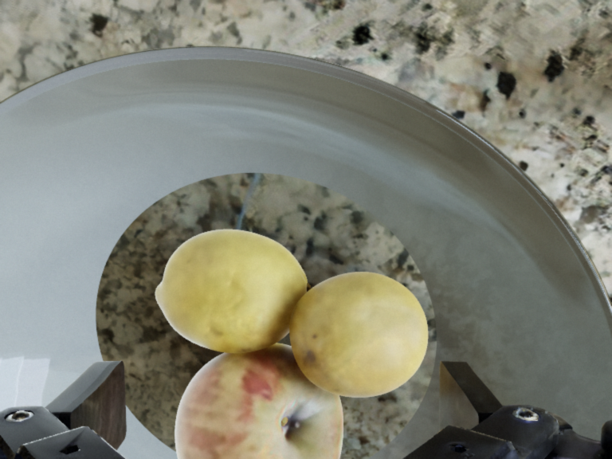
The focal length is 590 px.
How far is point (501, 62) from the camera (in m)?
0.272
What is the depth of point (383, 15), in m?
0.271
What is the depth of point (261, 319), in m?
0.259
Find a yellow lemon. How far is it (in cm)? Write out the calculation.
Position in the image: (358, 312)
Edge pixels: (289, 334), (427, 334)
Span in pixels = 427 - 289 = 138 px
Actual span ~ 6.1 cm
Depth = focal length * actual span / span in pixels = 590 * 6.1 / 138 = 26.1 cm
